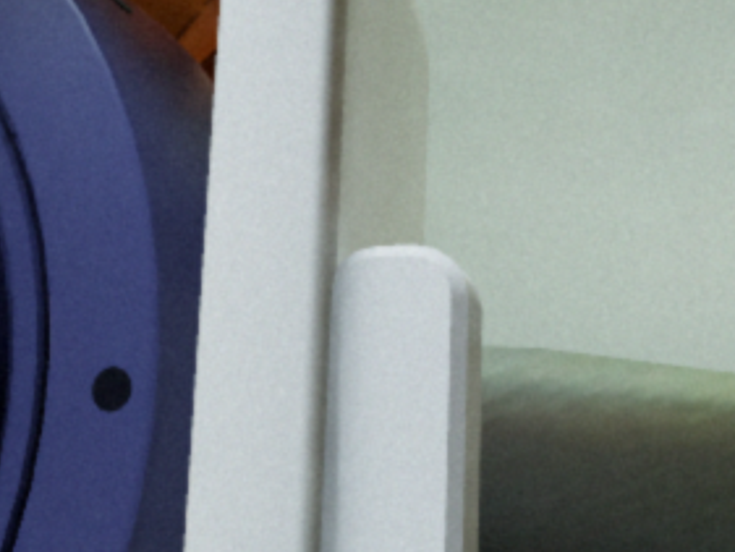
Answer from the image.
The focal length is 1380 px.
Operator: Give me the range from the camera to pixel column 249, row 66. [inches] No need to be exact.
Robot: 4 in
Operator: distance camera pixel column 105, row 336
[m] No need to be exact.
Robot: 0.14 m
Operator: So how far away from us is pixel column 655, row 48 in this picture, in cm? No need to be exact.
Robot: 37 cm
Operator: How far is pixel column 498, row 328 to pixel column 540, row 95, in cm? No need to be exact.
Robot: 7 cm
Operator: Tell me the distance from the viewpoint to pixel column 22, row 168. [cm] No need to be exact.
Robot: 15 cm
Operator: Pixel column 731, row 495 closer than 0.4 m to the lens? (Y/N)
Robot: Y
